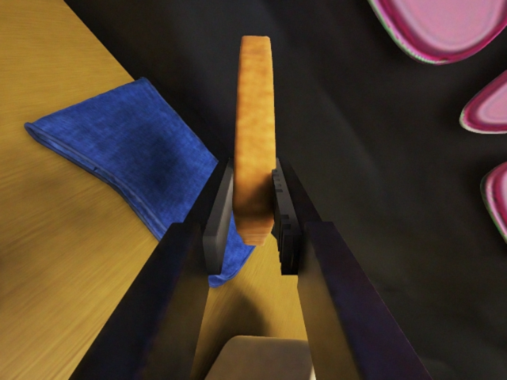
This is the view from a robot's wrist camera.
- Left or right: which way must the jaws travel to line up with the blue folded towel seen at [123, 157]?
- Left
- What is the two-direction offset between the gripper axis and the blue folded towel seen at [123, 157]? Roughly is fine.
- 0.18 m left, 0.06 m down
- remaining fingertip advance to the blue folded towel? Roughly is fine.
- 0.20 m
